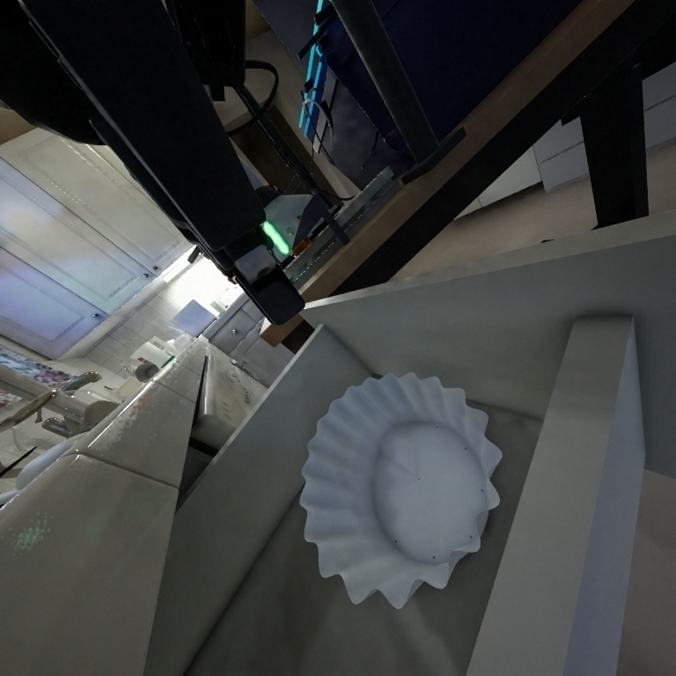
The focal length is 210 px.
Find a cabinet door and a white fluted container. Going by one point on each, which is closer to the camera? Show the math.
Cabinet door: pixel (108, 280), depth ≈ 141.0 cm
White fluted container: pixel (428, 518), depth ≈ 14.4 cm
Comparison: 14.4 < 141.0
Answer: white fluted container
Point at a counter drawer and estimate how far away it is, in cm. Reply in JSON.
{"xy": [234, 326], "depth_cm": 153.2}
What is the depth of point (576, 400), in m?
0.061
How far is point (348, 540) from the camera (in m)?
0.132
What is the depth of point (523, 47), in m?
0.362
